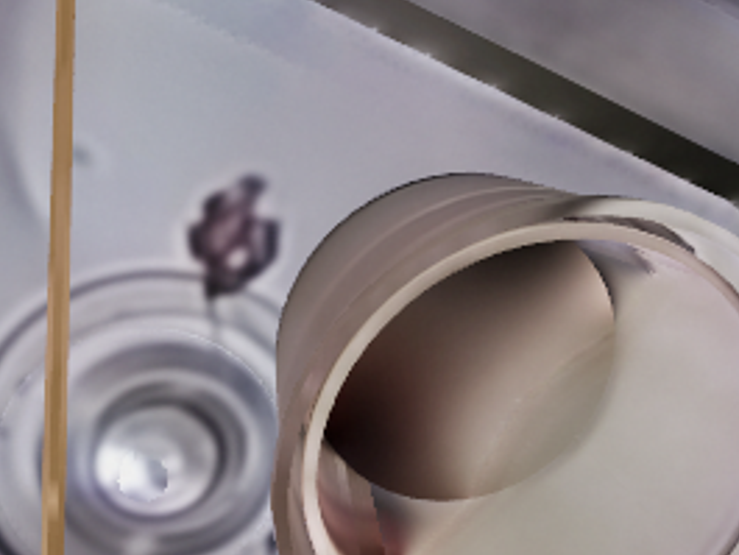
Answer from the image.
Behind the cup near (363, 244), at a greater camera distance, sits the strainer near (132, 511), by 46 millimeters.
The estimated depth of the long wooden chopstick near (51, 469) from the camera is 296 millimeters.
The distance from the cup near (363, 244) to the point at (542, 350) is 76 millimeters.
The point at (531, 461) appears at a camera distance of 328 millimeters.
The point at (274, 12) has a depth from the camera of 281 millimeters.
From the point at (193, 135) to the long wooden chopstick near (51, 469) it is 101 millimeters.
